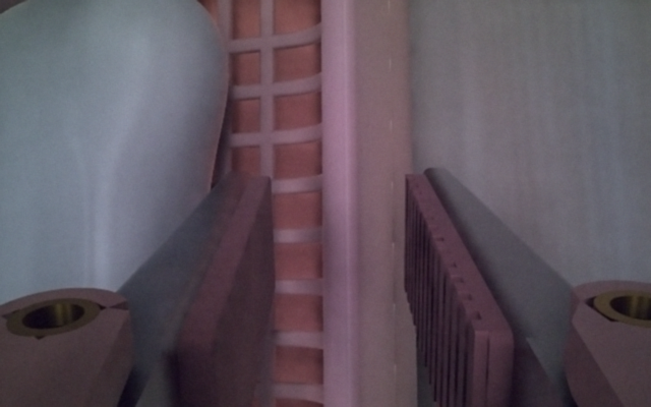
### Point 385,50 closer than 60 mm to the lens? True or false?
False.

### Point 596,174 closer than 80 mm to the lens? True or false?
False.

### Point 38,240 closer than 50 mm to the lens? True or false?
False.

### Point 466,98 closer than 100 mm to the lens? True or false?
False.

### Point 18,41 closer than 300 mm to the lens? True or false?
True.

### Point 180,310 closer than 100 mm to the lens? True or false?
True.

